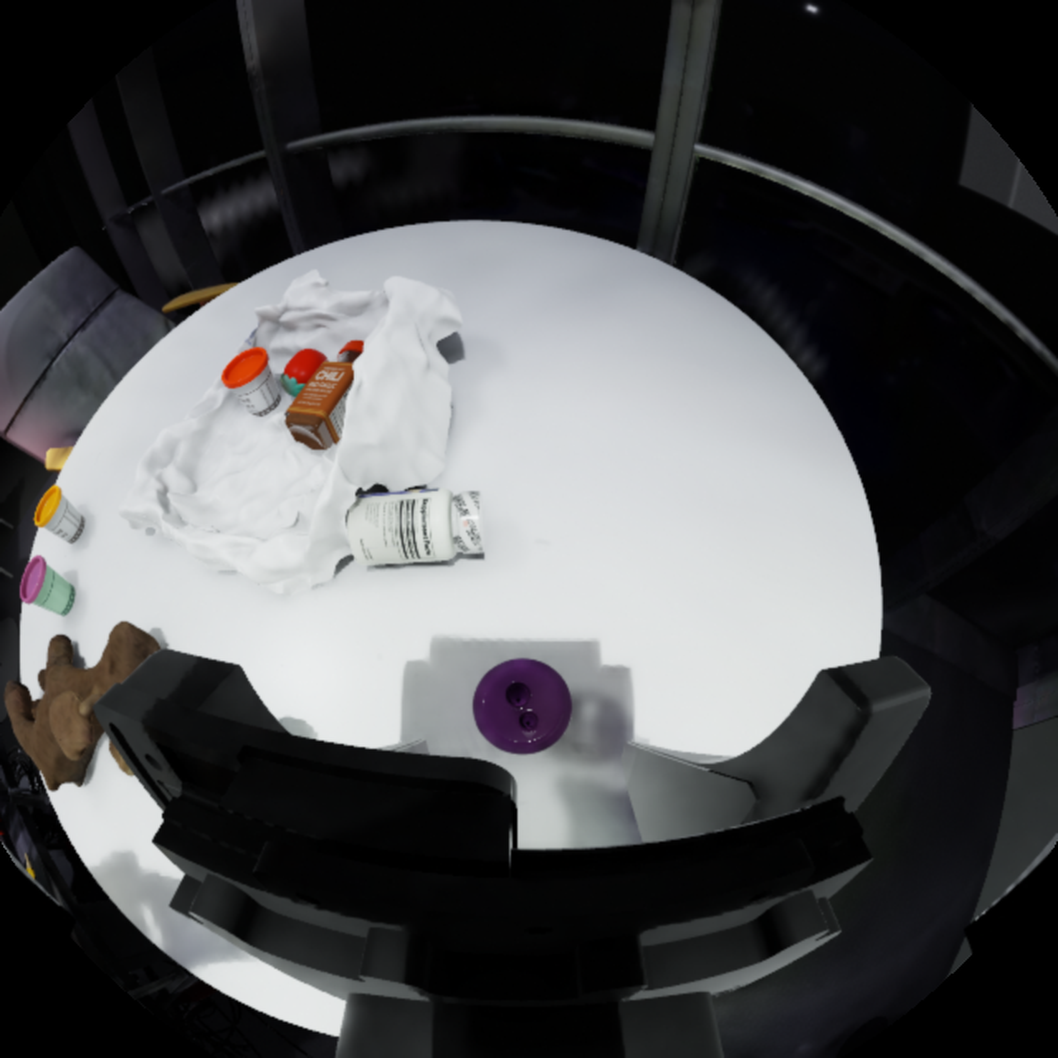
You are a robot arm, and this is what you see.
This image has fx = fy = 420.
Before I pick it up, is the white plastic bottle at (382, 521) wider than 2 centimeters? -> yes
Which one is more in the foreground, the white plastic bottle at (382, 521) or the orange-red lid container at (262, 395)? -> the white plastic bottle
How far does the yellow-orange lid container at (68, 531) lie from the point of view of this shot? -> 26.4 centimeters
